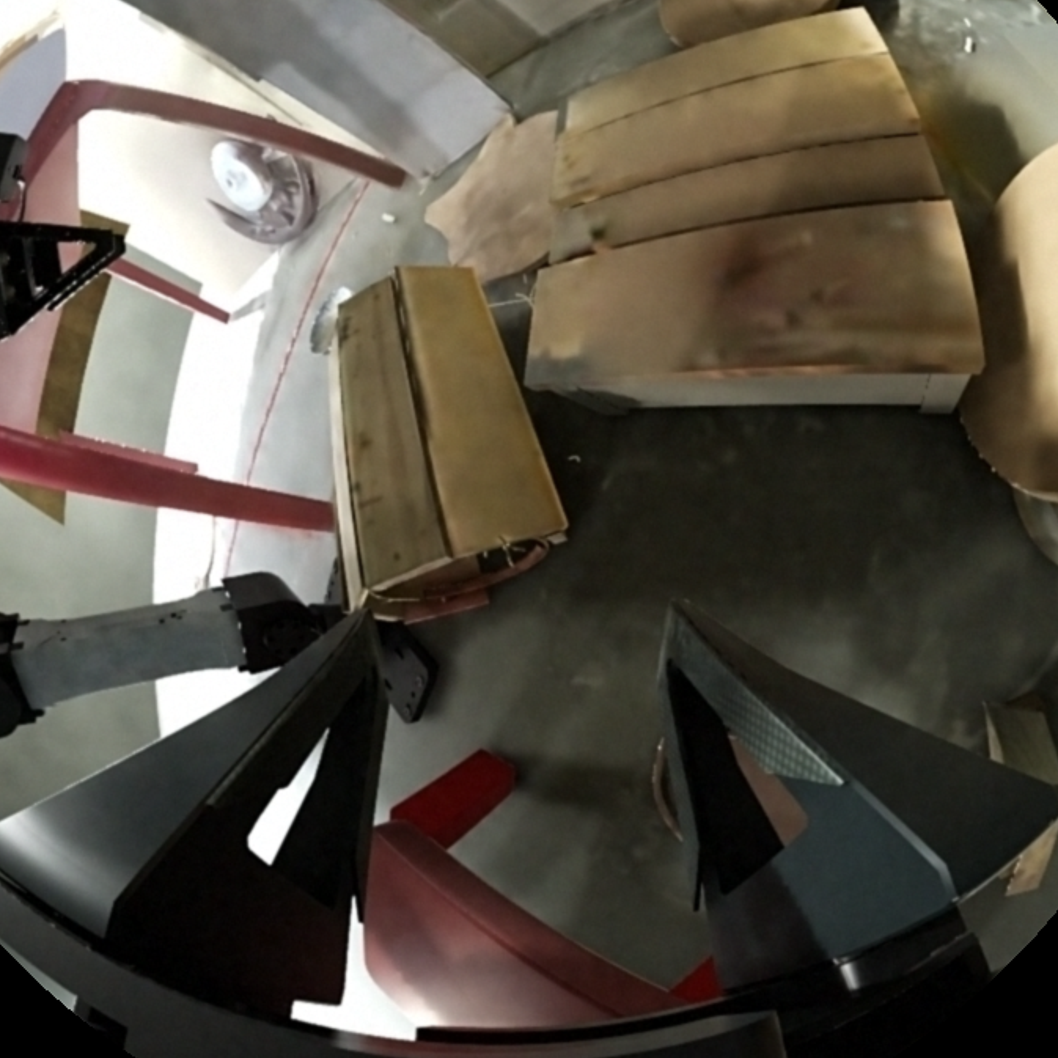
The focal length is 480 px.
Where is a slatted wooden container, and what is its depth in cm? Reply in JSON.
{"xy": [420, 522], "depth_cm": 23.9}
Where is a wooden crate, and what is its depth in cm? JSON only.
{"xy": [827, 304], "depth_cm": 15.4}
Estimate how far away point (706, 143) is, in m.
0.197
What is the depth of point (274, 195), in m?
0.788
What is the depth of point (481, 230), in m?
0.429
